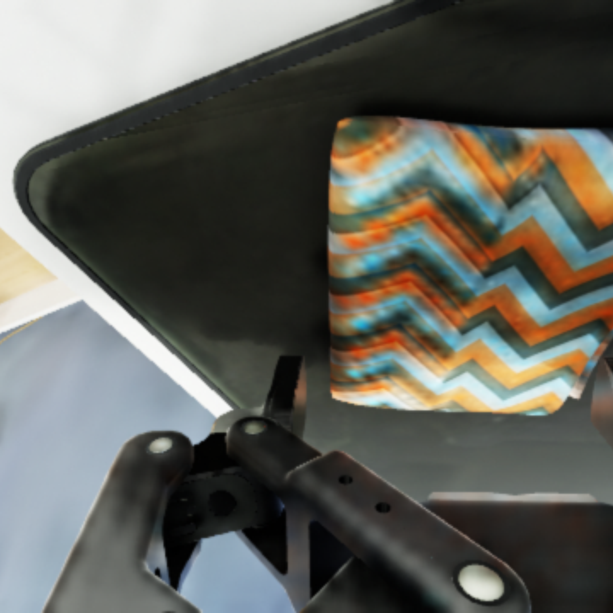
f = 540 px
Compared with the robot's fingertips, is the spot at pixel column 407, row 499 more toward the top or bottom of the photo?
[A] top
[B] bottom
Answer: [B]
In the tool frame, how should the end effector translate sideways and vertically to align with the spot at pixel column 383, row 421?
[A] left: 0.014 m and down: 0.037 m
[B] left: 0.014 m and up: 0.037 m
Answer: [A]
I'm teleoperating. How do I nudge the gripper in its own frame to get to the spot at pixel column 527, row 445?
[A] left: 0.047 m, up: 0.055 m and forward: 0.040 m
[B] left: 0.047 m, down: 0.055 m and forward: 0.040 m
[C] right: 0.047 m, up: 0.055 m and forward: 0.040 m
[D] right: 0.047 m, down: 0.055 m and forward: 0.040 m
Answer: [D]
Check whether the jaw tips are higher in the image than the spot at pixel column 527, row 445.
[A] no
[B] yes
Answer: [B]
